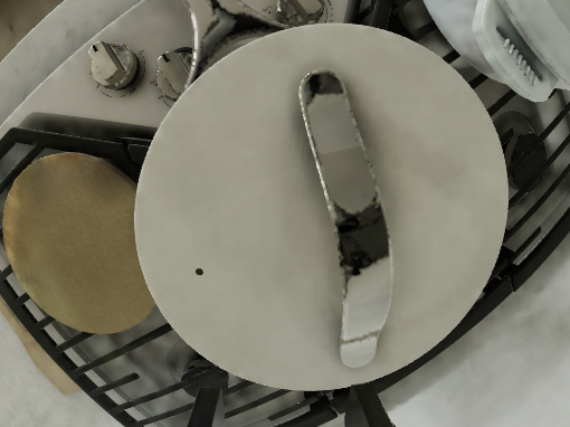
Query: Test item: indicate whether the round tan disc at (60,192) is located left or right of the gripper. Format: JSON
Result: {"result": "left"}
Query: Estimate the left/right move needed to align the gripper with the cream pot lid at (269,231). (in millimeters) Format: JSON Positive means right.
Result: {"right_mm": -5}
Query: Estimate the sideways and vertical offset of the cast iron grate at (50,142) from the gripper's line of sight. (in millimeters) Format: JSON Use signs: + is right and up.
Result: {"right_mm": -200, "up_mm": 88}
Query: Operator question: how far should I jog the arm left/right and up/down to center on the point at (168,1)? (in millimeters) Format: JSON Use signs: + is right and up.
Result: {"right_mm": -100, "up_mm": 222}
